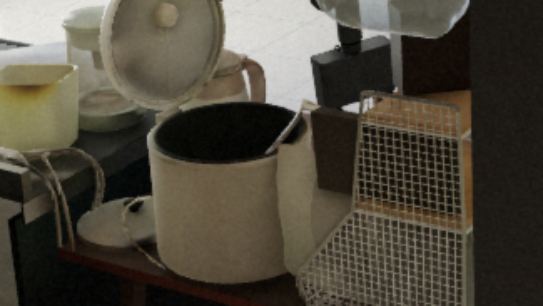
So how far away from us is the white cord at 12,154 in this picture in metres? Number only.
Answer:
2.99
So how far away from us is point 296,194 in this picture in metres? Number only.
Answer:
2.65
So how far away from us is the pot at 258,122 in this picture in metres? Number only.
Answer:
2.90
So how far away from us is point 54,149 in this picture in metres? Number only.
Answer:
3.02
